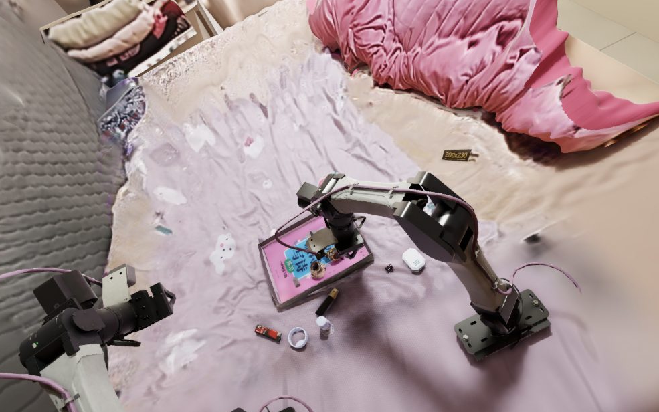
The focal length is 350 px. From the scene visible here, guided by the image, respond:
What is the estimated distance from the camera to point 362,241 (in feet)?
2.719

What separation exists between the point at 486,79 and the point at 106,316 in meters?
1.125

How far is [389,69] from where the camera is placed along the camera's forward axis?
1303mm

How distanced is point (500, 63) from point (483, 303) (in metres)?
0.743

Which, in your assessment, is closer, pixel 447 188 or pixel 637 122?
pixel 447 188

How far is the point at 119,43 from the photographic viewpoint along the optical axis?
1.997 meters

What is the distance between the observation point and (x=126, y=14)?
1.935 metres

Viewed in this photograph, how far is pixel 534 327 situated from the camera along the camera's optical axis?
2.544 ft

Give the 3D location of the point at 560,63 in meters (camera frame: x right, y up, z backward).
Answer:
(0.641, 0.396, -0.965)

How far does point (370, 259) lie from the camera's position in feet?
3.242

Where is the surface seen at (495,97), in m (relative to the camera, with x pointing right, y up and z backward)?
(0.501, 0.326, -1.049)

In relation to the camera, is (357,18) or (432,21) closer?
(432,21)

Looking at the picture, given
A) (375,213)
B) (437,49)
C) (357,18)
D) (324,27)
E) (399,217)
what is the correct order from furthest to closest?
(324,27) > (357,18) > (437,49) > (375,213) > (399,217)

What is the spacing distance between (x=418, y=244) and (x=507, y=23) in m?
0.940

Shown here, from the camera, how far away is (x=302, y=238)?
1.103 metres

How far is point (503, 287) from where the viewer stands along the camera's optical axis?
0.674m

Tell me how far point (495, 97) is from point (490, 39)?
0.727ft
